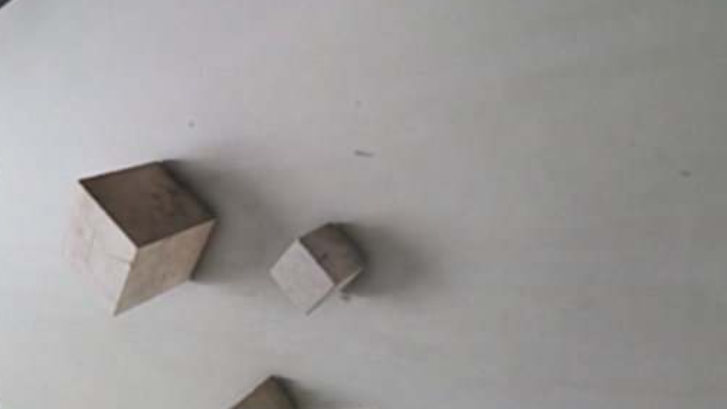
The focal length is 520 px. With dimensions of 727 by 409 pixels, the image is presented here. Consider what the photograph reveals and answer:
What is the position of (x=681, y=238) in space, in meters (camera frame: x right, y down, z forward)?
(0.143, 0.015, 0.269)

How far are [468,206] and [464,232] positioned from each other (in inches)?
0.64

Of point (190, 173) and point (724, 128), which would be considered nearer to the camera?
point (724, 128)

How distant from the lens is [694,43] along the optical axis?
9.72 inches

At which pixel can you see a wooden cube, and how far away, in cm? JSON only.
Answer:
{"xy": [117, 241], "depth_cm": 35.8}

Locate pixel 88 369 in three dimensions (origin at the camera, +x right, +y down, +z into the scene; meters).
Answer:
(-0.333, 0.197, 0.589)

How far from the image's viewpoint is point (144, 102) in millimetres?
425

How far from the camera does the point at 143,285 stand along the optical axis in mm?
391

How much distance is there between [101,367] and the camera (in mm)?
573

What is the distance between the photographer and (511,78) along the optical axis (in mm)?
284

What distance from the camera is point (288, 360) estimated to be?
16.44 inches

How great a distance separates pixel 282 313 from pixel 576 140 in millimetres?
243

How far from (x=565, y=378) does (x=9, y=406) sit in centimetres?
82.1

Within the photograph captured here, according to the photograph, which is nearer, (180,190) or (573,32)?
(573,32)

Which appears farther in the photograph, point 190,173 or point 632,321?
point 190,173

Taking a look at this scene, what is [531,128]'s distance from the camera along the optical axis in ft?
0.939

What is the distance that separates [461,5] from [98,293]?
0.330m

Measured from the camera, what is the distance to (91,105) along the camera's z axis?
462 millimetres
